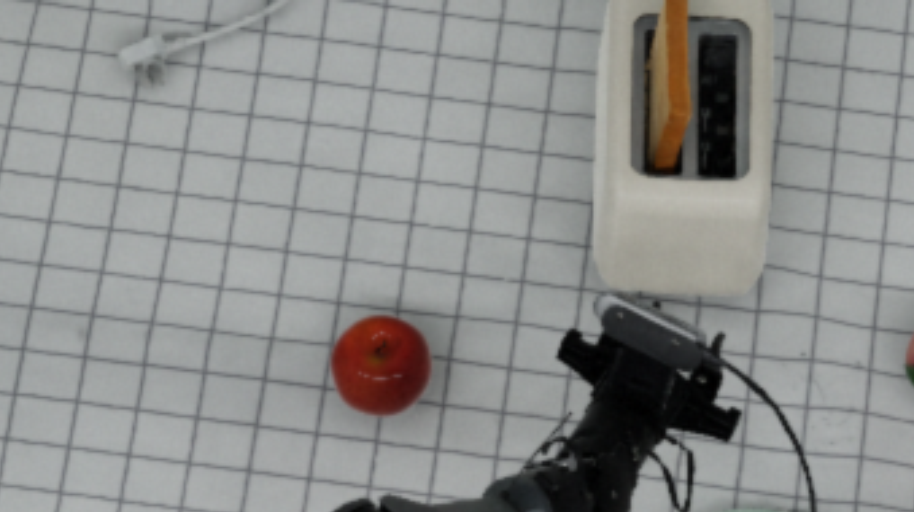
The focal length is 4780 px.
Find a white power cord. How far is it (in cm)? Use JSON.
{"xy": [152, 47], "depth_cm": 384.4}
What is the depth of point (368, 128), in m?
3.860
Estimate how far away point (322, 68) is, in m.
3.881
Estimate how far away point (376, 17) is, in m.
3.904
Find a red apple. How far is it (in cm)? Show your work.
Position in the image: (386, 348)
Edge pixels: (329, 366), (431, 366)
Apparent span = 431 - 329 = 102 px
Real span ≈ 7.9 cm
Distance = focal length · real span / apparent span = 4780 · 7.9 / 102 = 370.2 cm
